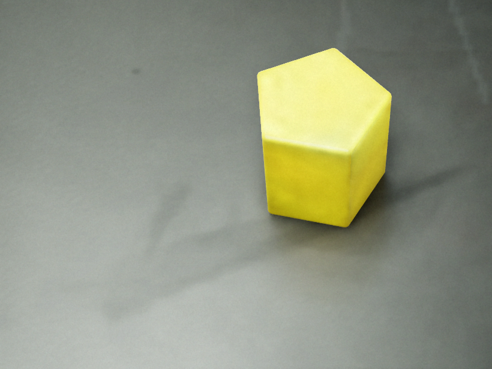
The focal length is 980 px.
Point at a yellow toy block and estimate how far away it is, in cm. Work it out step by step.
Pixel: (312, 180)
Opposite edges: (321, 51), (335, 225)
Apparent span = √((335 - 321)² + (225 - 51)²) = 175 px
True span ≈ 5.4 cm
Distance from the camera = focal length · true span / apparent span = 980 · 5.4 / 175 = 30.2 cm
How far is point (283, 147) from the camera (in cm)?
28.1
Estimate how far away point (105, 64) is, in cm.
35.0
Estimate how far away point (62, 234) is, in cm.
30.8
